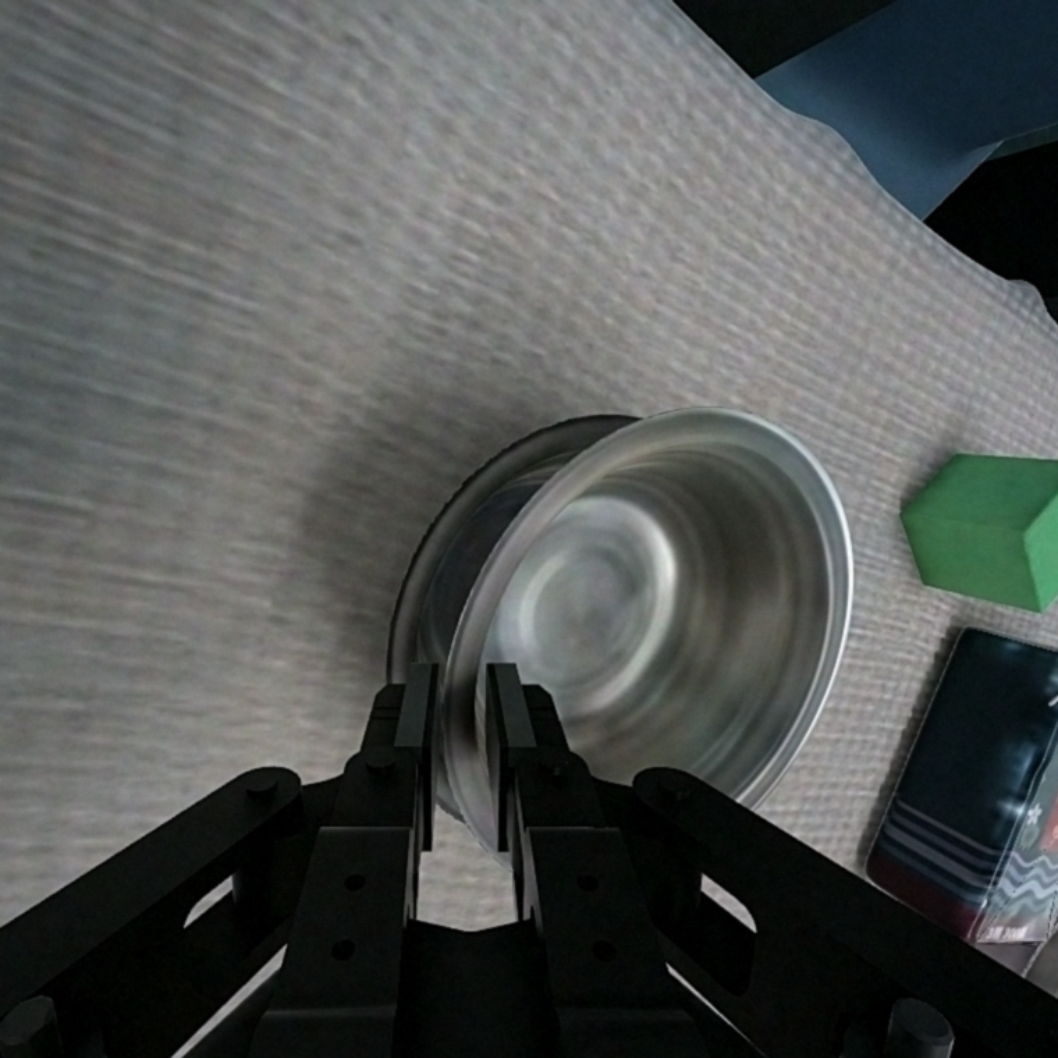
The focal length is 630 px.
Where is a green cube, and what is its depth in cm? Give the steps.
Pixel: (975, 517)
Edges: (994, 602), (1003, 456)
Span in pixels = √((1003 - 994)² + (602 - 456)²) = 146 px
Actual span ≈ 7.0 cm
Depth = focal length × actual span / span in pixels = 630 × 7.0 / 146 = 30.2 cm
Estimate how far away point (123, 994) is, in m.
0.075
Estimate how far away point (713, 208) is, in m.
0.233
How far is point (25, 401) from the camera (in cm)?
15.8
